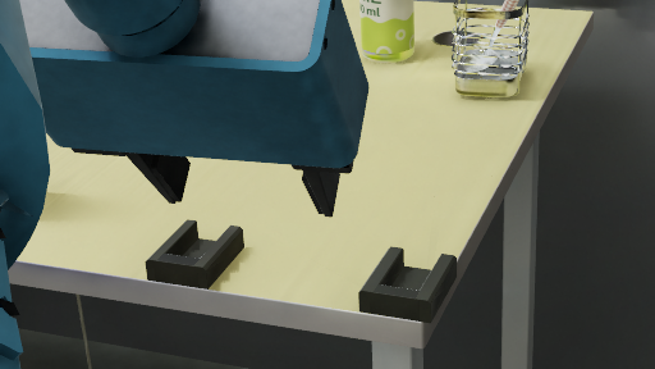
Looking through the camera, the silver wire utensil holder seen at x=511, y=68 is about 141.0 centimeters away.
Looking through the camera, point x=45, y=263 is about 104.5 centimeters away.
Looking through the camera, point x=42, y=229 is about 110.3 centimeters away.
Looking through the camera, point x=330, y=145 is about 49.0 centimeters away.
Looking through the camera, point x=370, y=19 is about 143.6 centimeters away.
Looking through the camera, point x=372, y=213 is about 110.1 centimeters away.
